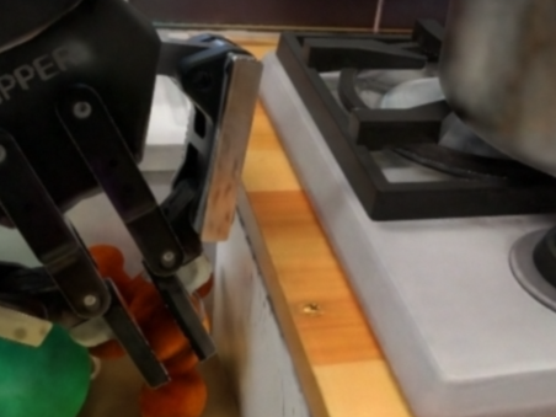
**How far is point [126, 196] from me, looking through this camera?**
Roughly 23.2 cm

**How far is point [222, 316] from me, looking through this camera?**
Roughly 34.2 cm

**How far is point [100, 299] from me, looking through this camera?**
Roughly 24.6 cm

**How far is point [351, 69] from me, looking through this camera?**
Roughly 32.5 cm

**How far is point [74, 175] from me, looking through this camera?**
Roughly 23.0 cm

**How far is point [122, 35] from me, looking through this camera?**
Roughly 22.1 cm

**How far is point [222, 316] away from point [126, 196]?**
Roughly 12.3 cm

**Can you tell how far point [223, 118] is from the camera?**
Roughly 23.5 cm

